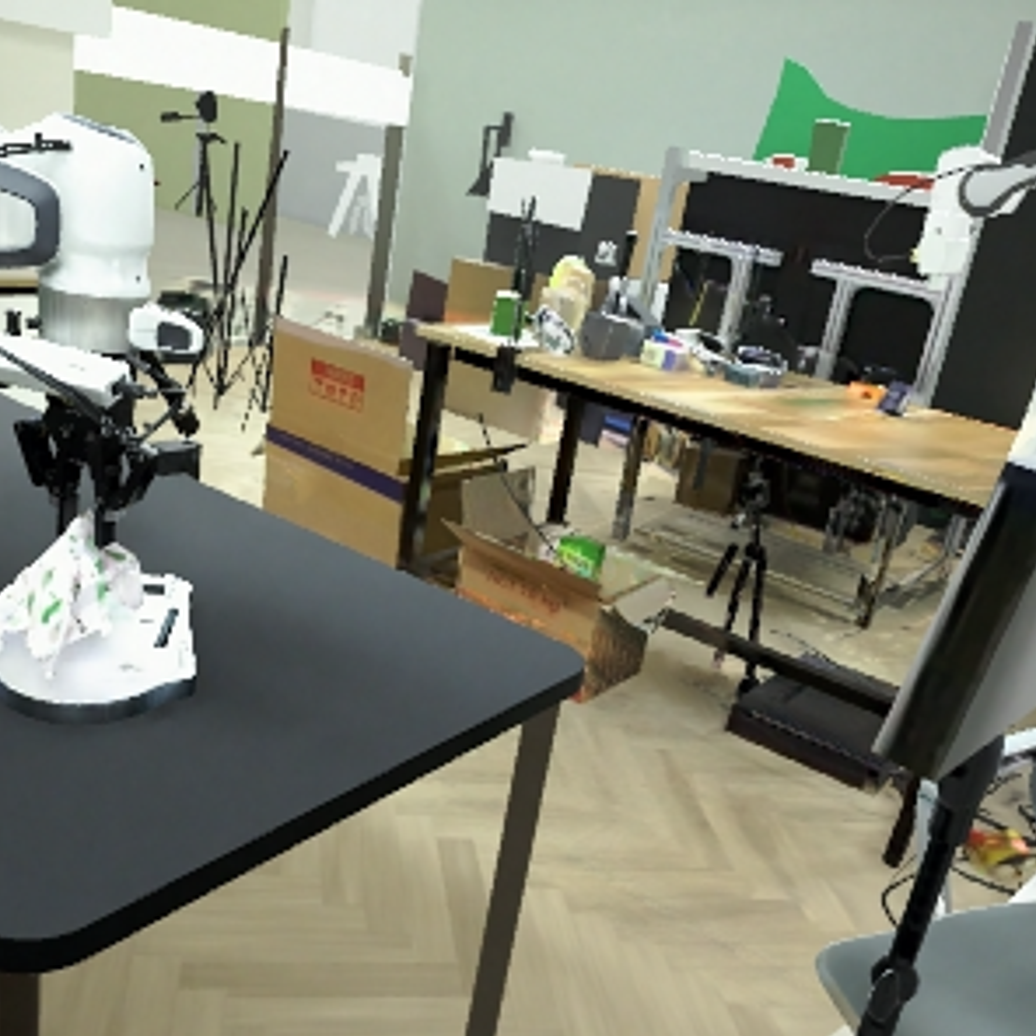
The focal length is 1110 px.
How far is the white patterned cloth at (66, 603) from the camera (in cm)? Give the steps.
True size ≈ 7.8 cm
Edges: (30, 567), (92, 629)
Size in pixels = sqrt((92 - 30)^2 + (629 - 567)^2) = 88 px
Depth = focal length * true size / size in pixels = 1110 * 7.8 / 88 = 98.4 cm
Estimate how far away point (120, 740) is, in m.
0.926
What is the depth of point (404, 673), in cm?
111.9
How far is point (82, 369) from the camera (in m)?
0.862
